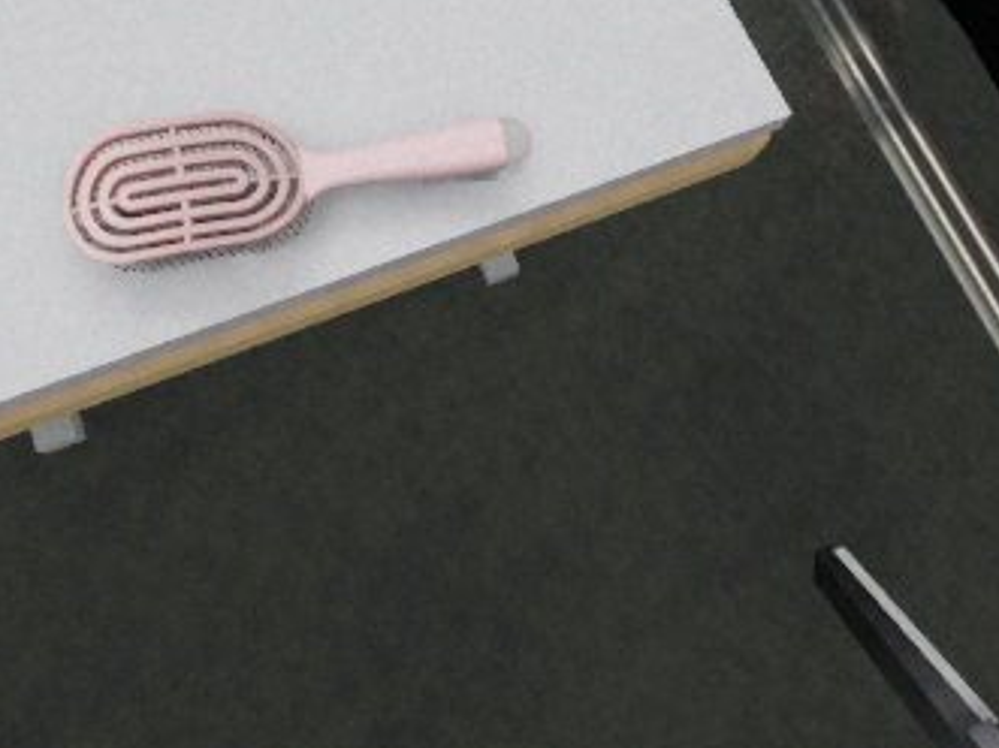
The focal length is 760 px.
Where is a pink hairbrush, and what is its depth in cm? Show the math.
Pixel: (393, 164)
Endpoints: (60, 210), (528, 132)
Apparent size = sqrt((528 - 60)^2 + (210 - 132)^2) = 474 px
Physical size: about 23.6 cm
Depth = focal length * physical size / apparent size = 760 * 23.6 / 474 = 37.8 cm
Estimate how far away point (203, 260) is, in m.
0.387
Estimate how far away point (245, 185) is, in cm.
38.1
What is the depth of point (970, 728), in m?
0.141
